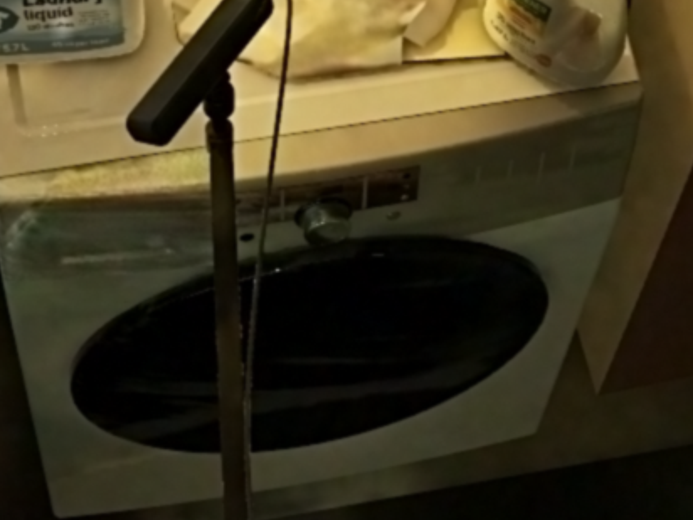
point-to-point distance the white bottle @ 552,15–the surface at 500,332: 0.55 m
point-to-point distance the surface at 502,71–the washing machine door @ 337,344: 0.42 m
point-to-point distance the surface at 51,386–the surface at 239,132: 0.50 m
point-to-point distance the surface at 103,15–the surface at 231,182: 0.34 m
nearer of the surface at 290,517 and the surface at 103,15: the surface at 103,15
the washing machine door @ 337,344 depth estimate: 2.67 m
viewer distance to the white bottle @ 552,15: 2.33 m
